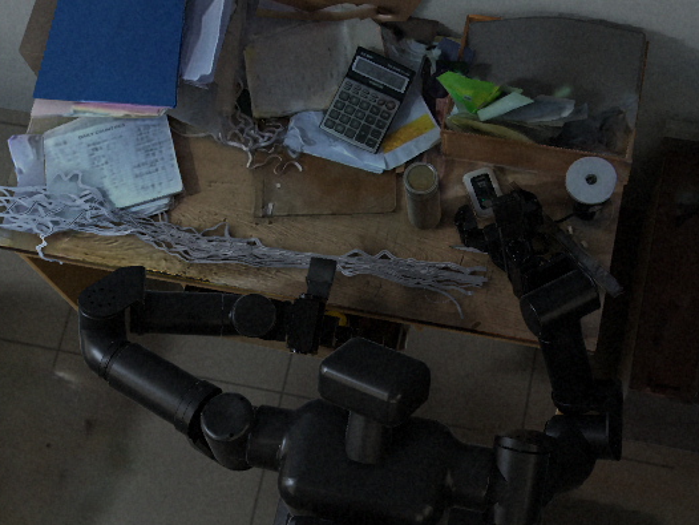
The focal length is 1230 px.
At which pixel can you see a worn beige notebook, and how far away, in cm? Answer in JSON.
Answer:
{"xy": [298, 73], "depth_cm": 246.8}

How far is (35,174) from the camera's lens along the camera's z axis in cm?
245.6

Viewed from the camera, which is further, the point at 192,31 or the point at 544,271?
the point at 192,31

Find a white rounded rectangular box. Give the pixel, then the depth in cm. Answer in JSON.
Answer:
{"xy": [484, 192], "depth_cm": 235.0}

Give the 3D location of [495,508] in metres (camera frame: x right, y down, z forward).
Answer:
(0.218, 0.369, 1.843)

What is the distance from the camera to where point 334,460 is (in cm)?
184.0

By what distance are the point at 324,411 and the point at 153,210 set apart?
0.72 m

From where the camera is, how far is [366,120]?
2410 mm

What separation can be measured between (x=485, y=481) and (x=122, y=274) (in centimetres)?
70.0

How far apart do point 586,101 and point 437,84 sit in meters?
0.28

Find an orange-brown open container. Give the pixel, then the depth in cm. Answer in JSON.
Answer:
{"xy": [513, 156], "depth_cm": 232.6}

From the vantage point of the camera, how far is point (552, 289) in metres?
2.02

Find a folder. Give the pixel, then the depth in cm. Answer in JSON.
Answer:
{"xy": [138, 32], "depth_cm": 234.0}

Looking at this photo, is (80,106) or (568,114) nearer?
(568,114)

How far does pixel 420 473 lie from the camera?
1.82m

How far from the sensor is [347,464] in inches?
72.27

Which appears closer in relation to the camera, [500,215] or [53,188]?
[500,215]

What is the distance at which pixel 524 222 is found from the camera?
2179 millimetres

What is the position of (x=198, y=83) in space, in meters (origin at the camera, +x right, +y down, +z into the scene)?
(-0.284, -0.337, 2.310)

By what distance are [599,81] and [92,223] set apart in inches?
40.06

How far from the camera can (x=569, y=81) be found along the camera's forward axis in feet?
7.49
